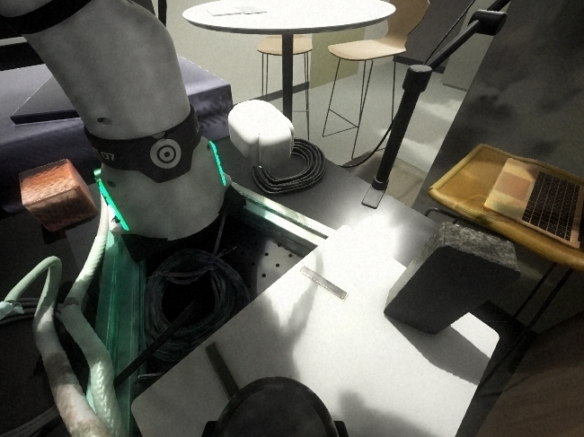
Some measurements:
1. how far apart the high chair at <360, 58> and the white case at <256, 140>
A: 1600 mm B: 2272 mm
A
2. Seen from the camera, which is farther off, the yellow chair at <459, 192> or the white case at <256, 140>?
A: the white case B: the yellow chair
B
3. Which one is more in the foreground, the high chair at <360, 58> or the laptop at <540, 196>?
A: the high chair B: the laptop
B
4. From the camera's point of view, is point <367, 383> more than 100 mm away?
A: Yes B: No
A
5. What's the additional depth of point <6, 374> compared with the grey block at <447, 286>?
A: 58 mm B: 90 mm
A
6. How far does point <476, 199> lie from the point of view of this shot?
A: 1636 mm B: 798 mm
B
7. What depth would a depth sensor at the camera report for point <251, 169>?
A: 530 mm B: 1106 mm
A
